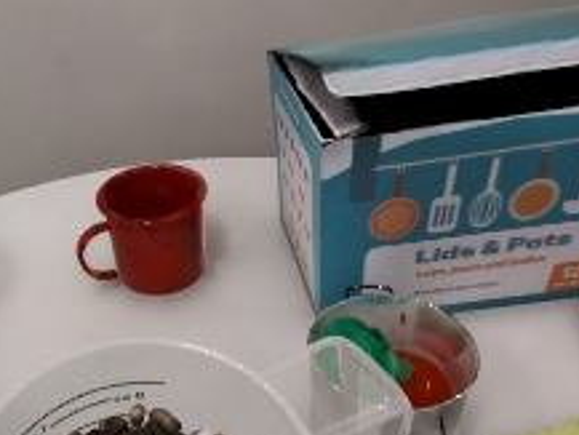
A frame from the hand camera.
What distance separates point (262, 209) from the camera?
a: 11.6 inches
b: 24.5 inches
b
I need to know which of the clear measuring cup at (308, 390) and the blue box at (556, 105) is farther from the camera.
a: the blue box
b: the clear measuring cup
a
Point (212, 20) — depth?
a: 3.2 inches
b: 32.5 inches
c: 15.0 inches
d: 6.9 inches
b
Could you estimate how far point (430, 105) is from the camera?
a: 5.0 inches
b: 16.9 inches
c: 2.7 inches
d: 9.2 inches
b
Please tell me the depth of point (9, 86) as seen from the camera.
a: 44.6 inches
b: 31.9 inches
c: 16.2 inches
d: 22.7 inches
b
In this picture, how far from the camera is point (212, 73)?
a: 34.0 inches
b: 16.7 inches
a
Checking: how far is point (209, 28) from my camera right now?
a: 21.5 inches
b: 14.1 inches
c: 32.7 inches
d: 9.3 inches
c
